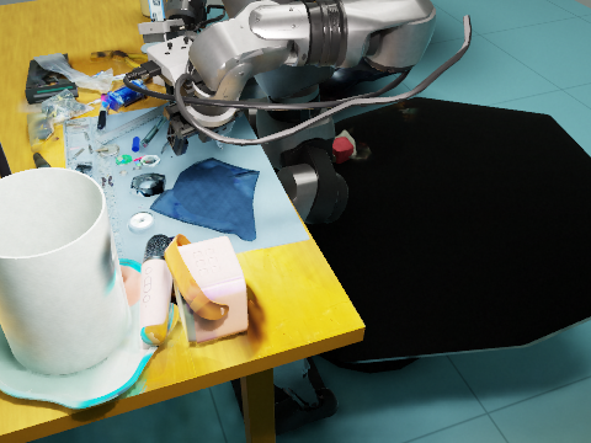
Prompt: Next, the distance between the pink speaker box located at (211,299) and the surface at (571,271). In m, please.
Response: 0.817

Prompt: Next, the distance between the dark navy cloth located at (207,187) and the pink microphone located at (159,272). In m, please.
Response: 0.213

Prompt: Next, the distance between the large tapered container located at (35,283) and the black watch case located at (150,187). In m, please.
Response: 0.342

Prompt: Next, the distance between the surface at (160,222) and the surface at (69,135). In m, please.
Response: 0.271

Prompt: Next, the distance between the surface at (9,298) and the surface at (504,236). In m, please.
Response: 0.964

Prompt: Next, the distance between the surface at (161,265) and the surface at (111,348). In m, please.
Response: 0.101

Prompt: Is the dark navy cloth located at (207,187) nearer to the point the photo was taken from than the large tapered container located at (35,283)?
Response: No

